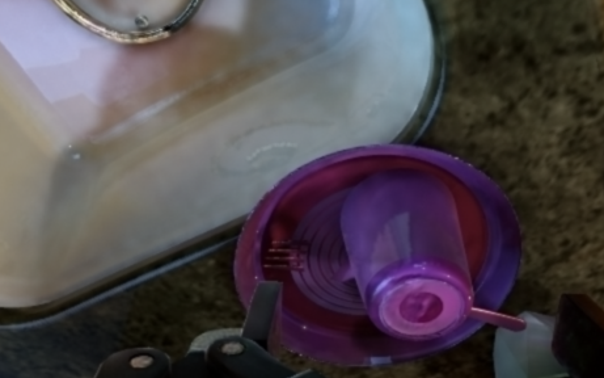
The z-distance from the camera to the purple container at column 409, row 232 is ten inches.
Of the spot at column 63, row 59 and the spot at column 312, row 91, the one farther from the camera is the spot at column 63, row 59.
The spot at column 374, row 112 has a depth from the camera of fourteen inches.
